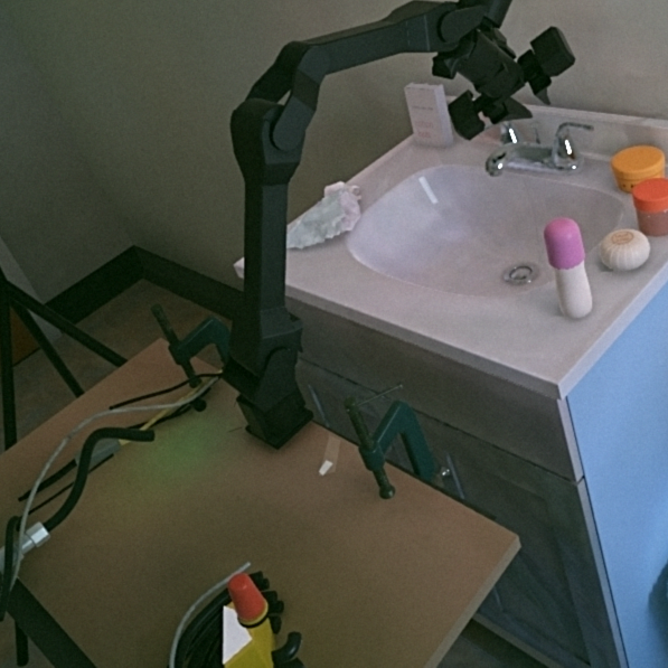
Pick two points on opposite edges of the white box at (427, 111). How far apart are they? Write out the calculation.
Actual size ≈ 11.2 cm
Edges: (422, 83), (435, 147)
Size in pixels = √((435 - 422)² + (147 - 83)²) = 65 px
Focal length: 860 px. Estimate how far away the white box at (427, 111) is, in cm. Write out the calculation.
Depth = focal length × actual size / size in pixels = 860 × 11.2 / 65 = 148.2 cm
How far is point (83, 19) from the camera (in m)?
2.335
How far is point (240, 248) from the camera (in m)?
2.521
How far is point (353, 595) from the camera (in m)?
0.841
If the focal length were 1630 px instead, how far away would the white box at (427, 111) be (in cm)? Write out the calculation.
Depth = focal length × actual size / size in pixels = 1630 × 11.2 / 65 = 280.9 cm
